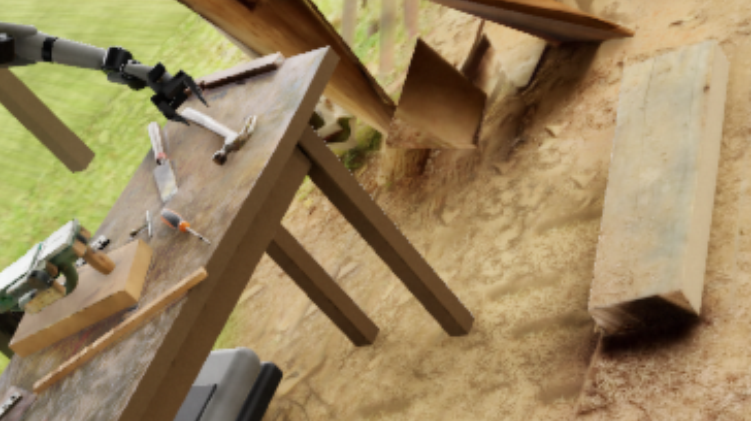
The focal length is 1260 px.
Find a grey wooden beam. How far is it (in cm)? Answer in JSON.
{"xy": [681, 89], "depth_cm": 317.4}
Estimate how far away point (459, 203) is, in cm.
356.2
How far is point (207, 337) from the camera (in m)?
2.495
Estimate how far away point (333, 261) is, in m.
3.723
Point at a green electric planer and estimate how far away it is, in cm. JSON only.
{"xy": [19, 279], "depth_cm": 251.8}
